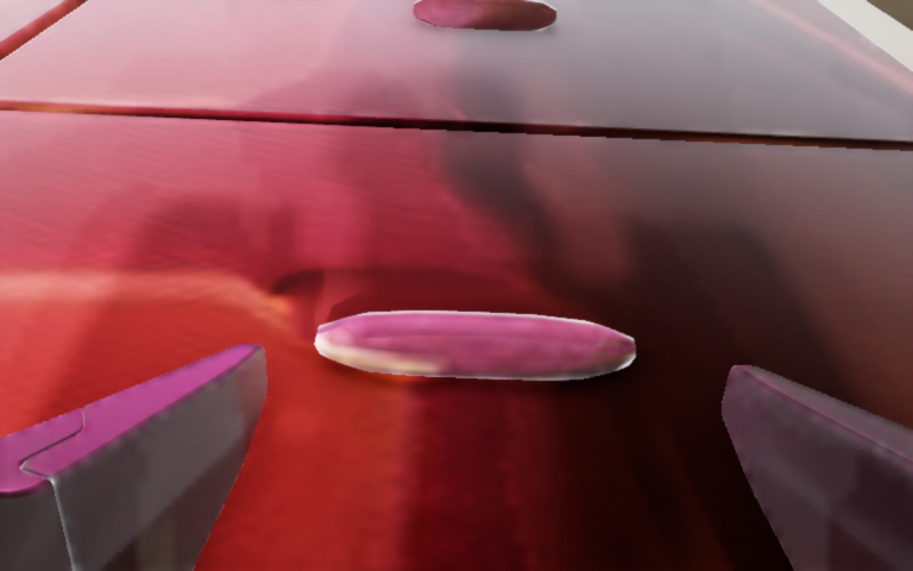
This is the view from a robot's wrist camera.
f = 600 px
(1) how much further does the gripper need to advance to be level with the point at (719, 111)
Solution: 18.1 centimetres
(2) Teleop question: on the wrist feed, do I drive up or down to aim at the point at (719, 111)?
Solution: Up
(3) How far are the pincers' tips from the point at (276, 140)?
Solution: 16.2 centimetres
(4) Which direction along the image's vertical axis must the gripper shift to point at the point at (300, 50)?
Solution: Up
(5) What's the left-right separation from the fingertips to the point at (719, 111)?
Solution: 11.1 centimetres right
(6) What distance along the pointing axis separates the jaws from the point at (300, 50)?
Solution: 22.4 centimetres
